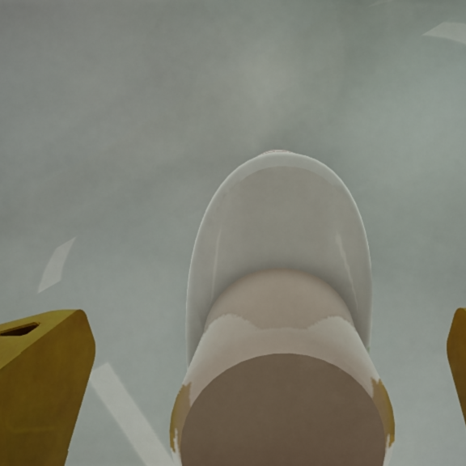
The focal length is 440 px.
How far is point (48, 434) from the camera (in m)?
0.082
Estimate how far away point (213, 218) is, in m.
0.085
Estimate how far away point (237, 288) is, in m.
0.080
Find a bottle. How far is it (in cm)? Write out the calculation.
Pixel: (323, 236)
Edge pixels: (190, 263), (368, 248)
Span in the image = sqrt((368 - 190)^2 + (263 - 248)^2) = 179 px
Real span ≈ 3.6 cm
Depth = focal length * real span / span in the image = 440 * 3.6 / 179 = 8.8 cm
